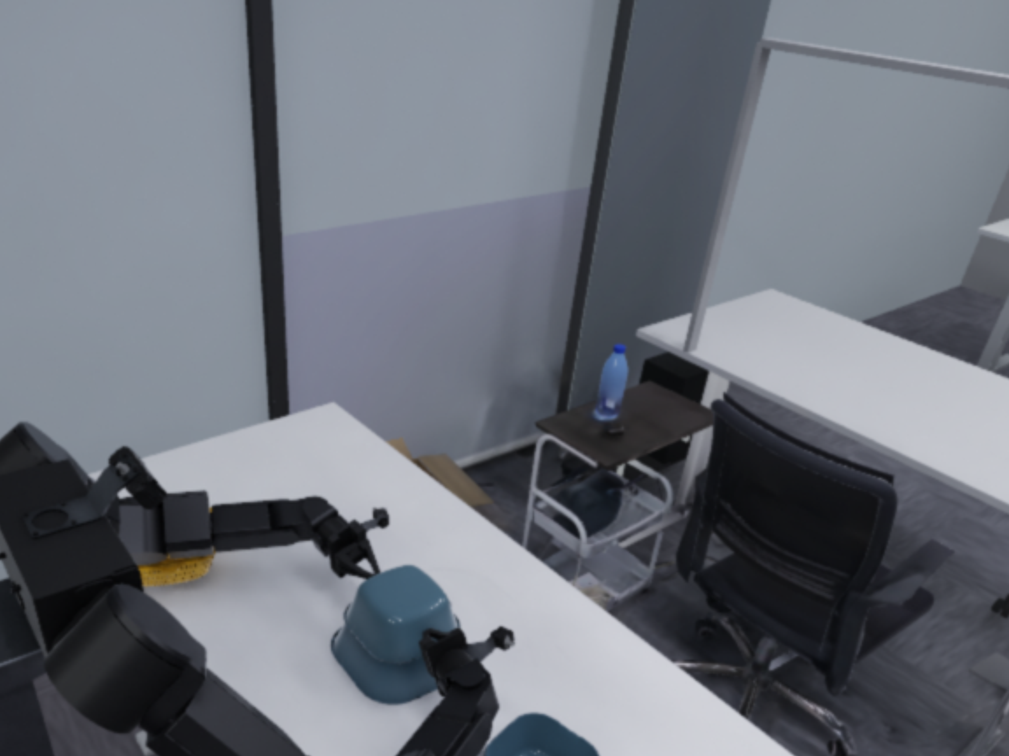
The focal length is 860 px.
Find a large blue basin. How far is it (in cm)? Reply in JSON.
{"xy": [414, 679], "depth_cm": 142.7}
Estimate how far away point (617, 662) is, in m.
1.528
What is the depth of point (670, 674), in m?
1.509
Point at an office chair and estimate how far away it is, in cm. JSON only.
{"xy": [829, 534], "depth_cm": 191.6}
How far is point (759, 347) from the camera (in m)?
2.696
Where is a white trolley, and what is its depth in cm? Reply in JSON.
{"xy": [640, 415], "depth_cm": 254.4}
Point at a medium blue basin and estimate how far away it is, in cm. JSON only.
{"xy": [414, 601], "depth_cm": 141.8}
